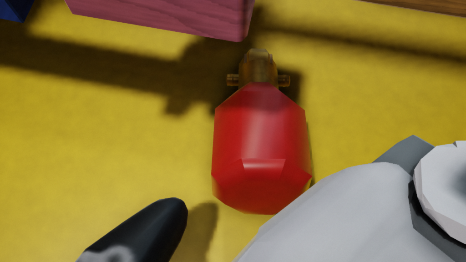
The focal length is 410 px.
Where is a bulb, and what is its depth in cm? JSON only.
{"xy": [260, 153], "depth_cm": 10.9}
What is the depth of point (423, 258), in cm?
2.2
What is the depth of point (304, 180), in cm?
11.3
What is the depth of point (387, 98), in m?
0.152
